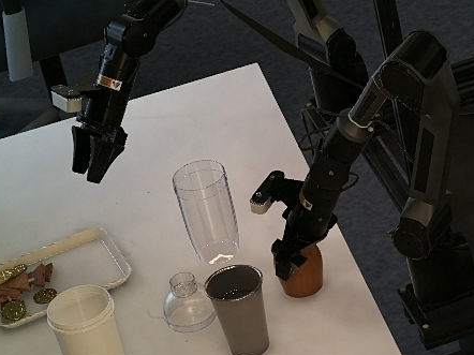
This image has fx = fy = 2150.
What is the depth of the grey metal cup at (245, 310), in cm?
322.5
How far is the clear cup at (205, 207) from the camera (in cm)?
348.9
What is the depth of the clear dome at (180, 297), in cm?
331.6
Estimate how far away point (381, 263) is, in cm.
463.3
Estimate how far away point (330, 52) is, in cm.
361.3
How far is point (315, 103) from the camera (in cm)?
374.3
